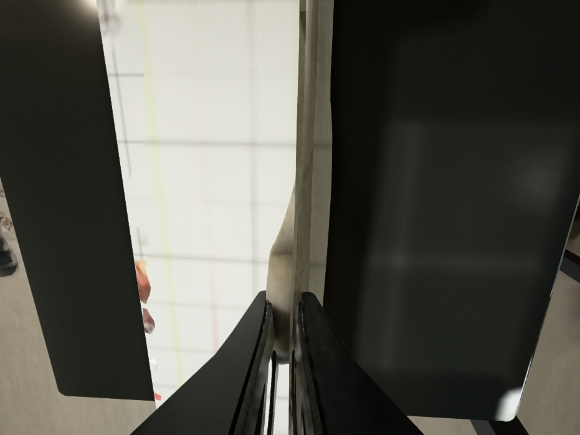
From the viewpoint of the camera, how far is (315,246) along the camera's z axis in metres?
0.23

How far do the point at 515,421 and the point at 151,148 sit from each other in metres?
0.55

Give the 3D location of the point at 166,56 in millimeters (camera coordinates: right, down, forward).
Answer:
(-76, -100, 203)

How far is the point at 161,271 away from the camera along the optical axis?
0.25 metres

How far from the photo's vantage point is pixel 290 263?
0.09 meters

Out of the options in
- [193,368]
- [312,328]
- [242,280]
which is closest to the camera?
[312,328]

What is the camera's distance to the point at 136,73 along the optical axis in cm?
20.8

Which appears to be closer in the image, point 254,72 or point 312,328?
point 312,328

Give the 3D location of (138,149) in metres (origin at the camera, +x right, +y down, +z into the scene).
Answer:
(-0.103, -0.046, 0.223)

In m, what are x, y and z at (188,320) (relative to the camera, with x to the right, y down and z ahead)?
(-0.081, 0.082, 0.264)

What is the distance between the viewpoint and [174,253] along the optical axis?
246 mm

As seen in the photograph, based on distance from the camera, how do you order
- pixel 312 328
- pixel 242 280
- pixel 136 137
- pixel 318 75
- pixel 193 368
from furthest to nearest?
pixel 193 368 > pixel 242 280 > pixel 136 137 > pixel 318 75 > pixel 312 328

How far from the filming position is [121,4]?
19.5cm

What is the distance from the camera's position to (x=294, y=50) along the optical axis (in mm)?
196

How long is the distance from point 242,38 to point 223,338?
8.56 inches

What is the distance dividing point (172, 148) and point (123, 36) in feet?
0.23

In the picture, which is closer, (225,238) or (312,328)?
(312,328)

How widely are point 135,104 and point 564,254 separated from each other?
1.13 meters

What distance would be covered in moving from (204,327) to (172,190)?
0.371ft

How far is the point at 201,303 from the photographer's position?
0.26m

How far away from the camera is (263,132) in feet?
0.70

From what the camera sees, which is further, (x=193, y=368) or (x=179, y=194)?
(x=193, y=368)

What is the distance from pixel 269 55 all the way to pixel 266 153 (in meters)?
0.06
